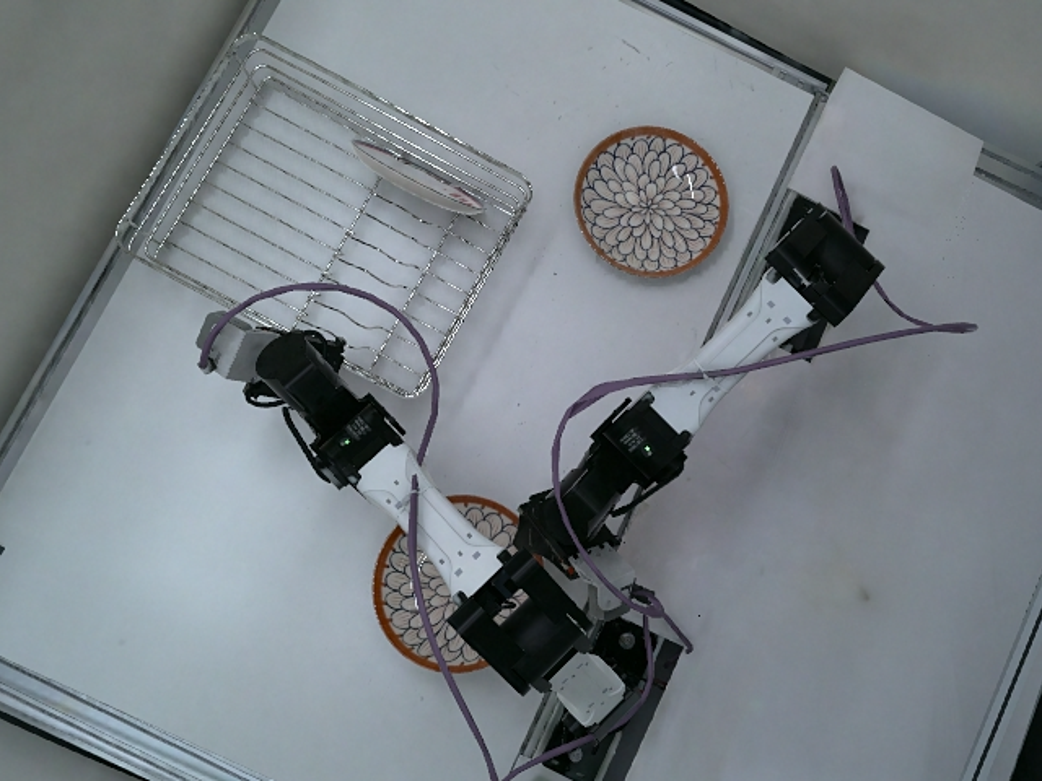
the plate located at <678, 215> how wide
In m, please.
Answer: 0.21m
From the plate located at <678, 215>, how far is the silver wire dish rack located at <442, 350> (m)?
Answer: 0.37m
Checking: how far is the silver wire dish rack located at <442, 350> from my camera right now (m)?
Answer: 1.24m
